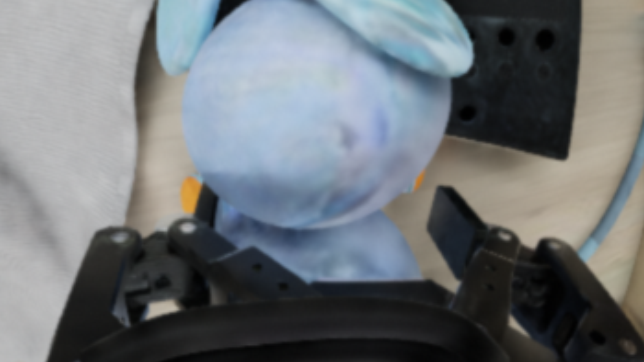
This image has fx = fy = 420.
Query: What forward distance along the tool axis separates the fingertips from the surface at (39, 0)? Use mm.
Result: 66mm.
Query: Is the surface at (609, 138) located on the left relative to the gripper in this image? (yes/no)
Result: No.
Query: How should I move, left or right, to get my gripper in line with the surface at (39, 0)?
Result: Left.
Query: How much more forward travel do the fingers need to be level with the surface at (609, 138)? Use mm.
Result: 67mm.
